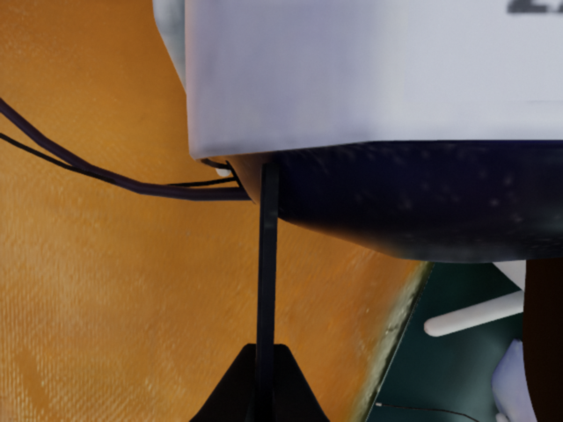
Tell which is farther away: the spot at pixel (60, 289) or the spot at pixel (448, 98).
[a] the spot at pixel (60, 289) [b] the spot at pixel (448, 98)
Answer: a
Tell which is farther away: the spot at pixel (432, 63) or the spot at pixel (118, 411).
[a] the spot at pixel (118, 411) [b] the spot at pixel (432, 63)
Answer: a
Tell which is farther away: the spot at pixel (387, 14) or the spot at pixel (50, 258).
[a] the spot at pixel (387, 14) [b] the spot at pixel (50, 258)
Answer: b
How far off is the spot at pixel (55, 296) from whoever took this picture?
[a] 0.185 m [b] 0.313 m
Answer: b
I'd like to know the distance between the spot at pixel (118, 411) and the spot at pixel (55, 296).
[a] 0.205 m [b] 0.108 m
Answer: b
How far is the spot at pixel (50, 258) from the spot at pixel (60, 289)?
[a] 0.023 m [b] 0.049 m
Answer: a
